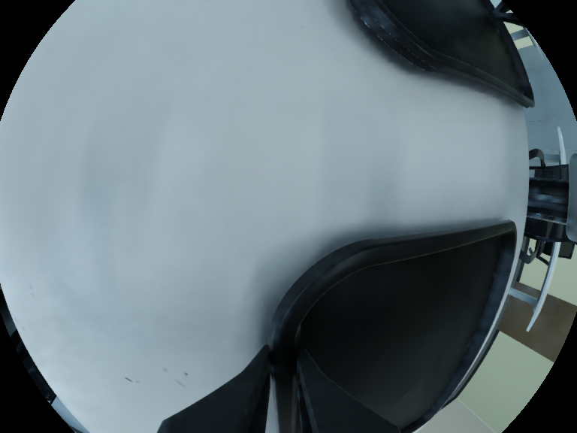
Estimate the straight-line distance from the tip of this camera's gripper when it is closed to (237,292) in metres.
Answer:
0.04

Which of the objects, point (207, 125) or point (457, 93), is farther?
point (457, 93)

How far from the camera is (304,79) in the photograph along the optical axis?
0.09 m

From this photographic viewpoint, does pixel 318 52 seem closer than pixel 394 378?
Yes

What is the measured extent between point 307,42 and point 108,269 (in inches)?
6.76

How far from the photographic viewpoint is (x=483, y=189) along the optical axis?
0.460 feet

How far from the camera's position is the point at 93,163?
0.248 ft

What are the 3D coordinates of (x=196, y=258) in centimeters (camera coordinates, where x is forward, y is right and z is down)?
(9.6, -4.6, 2.1)

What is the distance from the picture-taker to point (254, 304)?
10.6 cm

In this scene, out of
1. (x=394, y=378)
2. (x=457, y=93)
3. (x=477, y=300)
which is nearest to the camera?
(x=457, y=93)

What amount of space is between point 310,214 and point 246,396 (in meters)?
0.08

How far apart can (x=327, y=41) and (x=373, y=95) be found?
0.04 m

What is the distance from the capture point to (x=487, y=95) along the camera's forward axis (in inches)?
5.21

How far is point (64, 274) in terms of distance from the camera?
76mm

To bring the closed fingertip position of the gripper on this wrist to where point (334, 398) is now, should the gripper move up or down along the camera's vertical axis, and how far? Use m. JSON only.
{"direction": "up", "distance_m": 0.019}

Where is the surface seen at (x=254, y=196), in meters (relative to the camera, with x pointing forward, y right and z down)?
(0.098, -0.016, -0.009)

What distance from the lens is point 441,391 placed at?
0.658 ft

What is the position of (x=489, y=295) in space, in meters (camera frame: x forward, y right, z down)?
(0.173, 0.269, 0.106)

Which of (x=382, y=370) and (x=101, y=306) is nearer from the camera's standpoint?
(x=101, y=306)

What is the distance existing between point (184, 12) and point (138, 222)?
0.417 ft

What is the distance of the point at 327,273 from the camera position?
0.08 m

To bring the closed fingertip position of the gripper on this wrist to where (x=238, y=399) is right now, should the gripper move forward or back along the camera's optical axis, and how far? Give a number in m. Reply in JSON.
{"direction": "back", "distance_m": 0.053}

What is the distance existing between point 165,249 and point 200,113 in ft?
0.23

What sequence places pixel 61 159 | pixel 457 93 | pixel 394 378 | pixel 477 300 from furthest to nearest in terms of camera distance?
1. pixel 477 300
2. pixel 394 378
3. pixel 457 93
4. pixel 61 159

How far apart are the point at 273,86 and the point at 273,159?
39 millimetres

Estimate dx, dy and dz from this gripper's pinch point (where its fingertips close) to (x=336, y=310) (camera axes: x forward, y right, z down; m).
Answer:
(0.009, 0.029, -0.022)

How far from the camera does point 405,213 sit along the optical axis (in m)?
0.12
